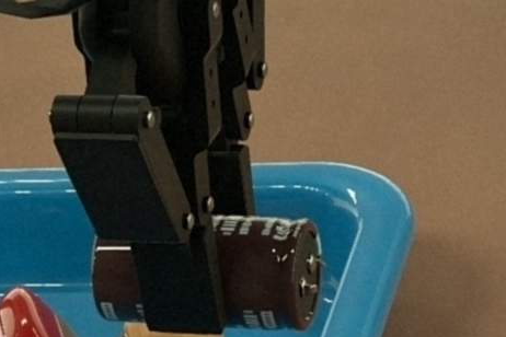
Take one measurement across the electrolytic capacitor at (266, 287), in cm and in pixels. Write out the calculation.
Actual span ≈ 3.2 cm
Edge pixels: (265, 330), (270, 216)
Span in the image = √((270 - 265)² + (330 - 216)²) = 114 px
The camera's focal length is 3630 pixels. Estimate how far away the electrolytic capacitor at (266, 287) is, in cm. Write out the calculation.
Distance = focal length · actual span / span in the image = 3630 · 3.2 / 114 = 101.9 cm
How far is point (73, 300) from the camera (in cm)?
123.5
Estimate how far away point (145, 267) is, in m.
1.03
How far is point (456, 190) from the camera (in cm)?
125.3
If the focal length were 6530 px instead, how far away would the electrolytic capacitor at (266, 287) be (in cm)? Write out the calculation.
Distance = focal length · actual span / span in the image = 6530 · 3.2 / 114 = 183.3 cm
